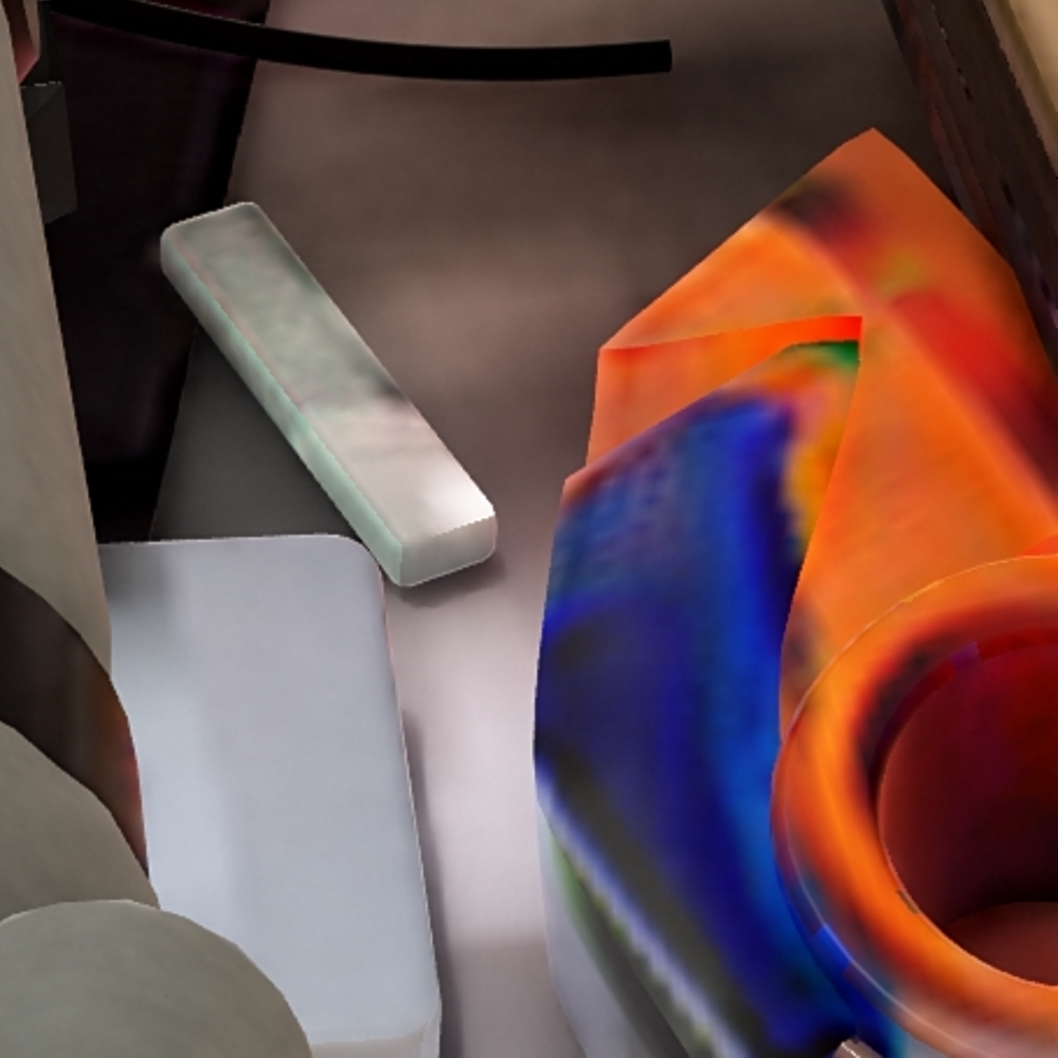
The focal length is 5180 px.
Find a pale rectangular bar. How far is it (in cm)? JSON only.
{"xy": [359, 445], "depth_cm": 79.4}
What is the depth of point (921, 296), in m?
0.757
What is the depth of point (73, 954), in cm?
35.2
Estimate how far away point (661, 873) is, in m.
0.689
